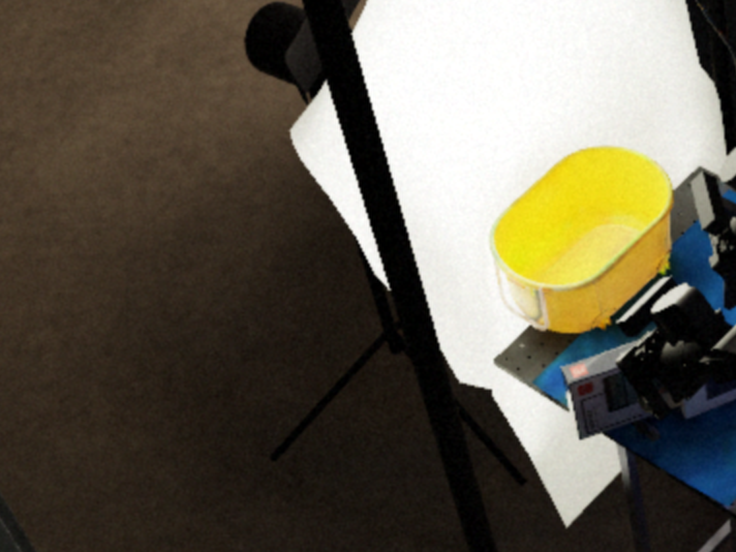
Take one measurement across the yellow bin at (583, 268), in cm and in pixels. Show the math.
Real span: about 22.9 cm
Opposite edges: (534, 184), (635, 292)
Apparent span = sqrt((635 - 534)^2 + (292 - 184)^2) = 148 px
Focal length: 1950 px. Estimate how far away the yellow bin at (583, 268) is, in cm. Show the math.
Distance from the camera = focal length * real span / apparent span = 1950 * 22.9 / 148 = 301.7 cm
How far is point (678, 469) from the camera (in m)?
2.81
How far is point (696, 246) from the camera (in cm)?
305.8
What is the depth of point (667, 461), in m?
2.83
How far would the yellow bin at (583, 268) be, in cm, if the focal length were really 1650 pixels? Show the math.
Distance from the camera = focal length * real span / apparent span = 1650 * 22.9 / 148 = 255.3 cm
